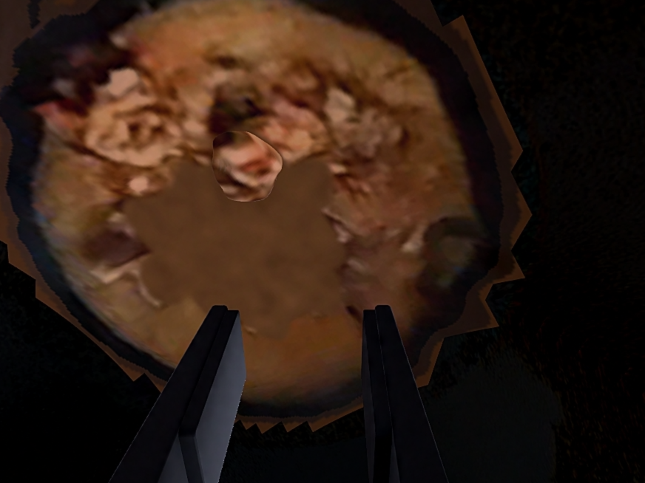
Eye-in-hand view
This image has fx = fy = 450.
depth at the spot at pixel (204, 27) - 7 in
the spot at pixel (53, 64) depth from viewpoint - 7 in
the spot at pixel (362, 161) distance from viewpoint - 7 in
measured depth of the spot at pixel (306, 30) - 6 in
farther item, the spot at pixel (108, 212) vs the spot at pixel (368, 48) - the spot at pixel (108, 212)
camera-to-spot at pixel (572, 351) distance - 7 in
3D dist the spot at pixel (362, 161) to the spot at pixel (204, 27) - 3 in
